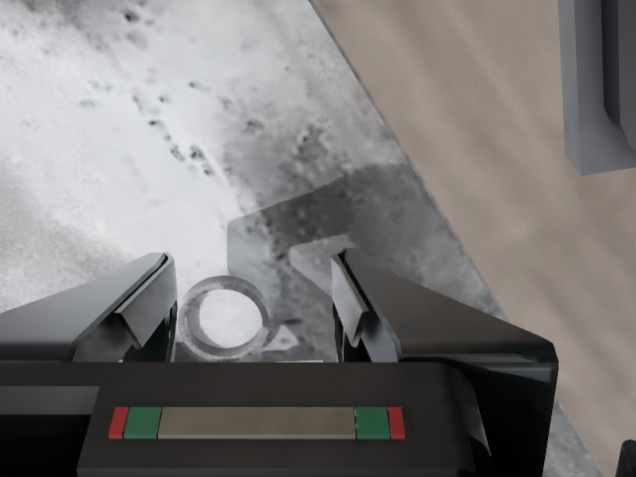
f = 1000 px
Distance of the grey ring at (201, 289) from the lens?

Approximately 22.6 centimetres

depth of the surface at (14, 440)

Approximately 12.3 centimetres

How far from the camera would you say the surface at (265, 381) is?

Approximately 12.0 centimetres

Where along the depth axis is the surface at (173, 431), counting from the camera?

Approximately 11.1 centimetres

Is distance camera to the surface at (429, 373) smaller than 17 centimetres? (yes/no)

Yes

